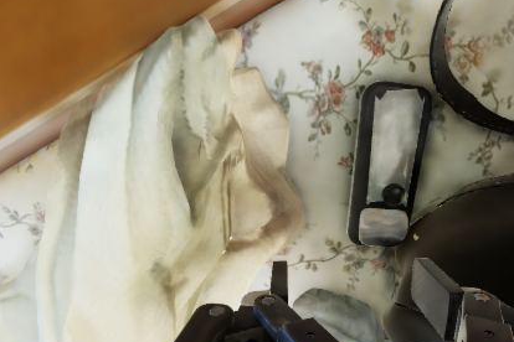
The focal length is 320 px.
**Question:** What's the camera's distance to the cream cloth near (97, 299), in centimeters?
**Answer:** 17 cm

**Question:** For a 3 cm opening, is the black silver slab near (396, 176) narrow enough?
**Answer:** No

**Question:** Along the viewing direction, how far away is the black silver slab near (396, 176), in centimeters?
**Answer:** 27 cm

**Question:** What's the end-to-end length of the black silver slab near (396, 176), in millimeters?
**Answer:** 139 mm

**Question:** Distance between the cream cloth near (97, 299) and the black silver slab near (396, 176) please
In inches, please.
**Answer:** 9 in

